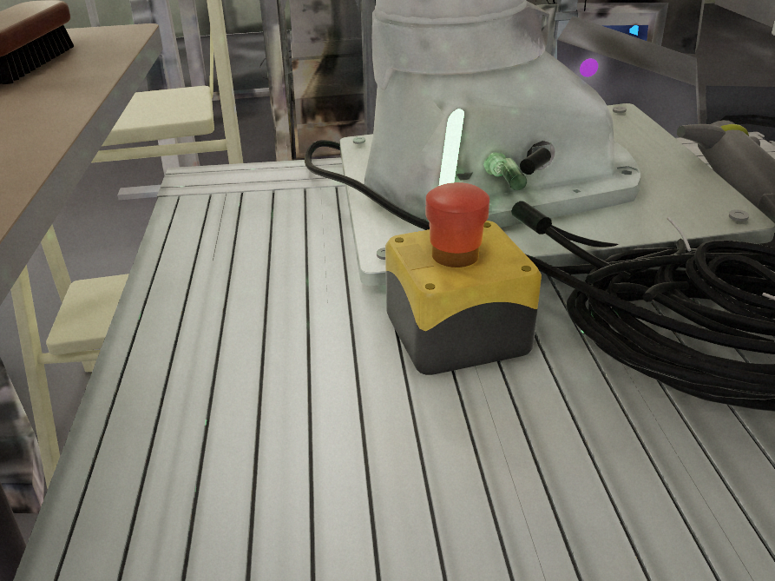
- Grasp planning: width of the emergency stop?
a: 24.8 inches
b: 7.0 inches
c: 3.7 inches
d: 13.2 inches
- c
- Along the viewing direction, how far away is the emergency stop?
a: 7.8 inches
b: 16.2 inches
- b
